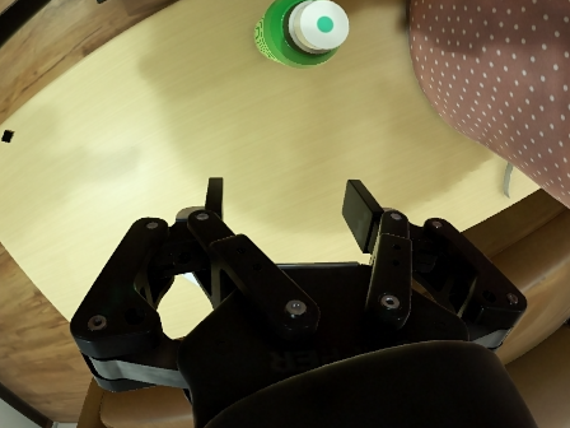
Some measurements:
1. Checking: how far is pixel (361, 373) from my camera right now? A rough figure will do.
~4 cm.
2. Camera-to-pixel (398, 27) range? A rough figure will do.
~36 cm.
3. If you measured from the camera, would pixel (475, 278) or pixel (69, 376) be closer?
Pixel (475, 278).
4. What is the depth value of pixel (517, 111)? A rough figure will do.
~24 cm.
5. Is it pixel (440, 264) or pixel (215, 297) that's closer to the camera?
Pixel (215, 297).
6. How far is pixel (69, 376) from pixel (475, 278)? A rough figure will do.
~194 cm.
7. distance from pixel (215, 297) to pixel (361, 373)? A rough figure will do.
~8 cm.
